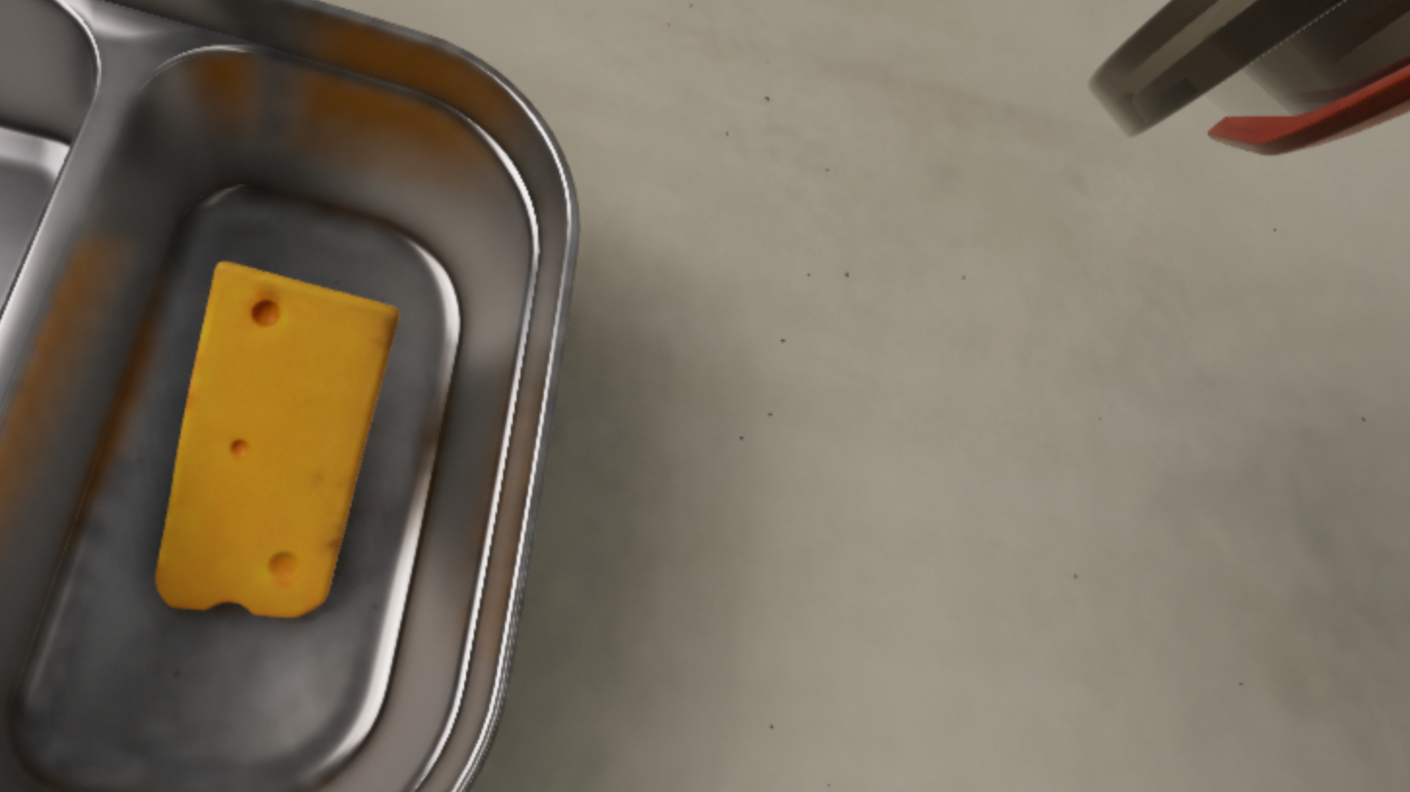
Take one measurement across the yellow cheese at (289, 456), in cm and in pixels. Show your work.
Real size ≈ 3.4 cm
Endpoints: (180, 429), (357, 473)
Apparent size = √((357 − 180)² + (473 − 429)²) = 182 px
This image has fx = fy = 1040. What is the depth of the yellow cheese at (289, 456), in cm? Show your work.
Distance from the camera = focal length × real size / apparent size = 1040 × 3.4 / 182 = 19.4 cm
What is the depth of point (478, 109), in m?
0.208
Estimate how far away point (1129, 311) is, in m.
0.303
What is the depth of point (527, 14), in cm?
29.0
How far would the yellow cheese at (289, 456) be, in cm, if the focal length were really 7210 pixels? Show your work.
Distance from the camera = focal length × real size / apparent size = 7210 × 3.4 / 182 = 134.7 cm
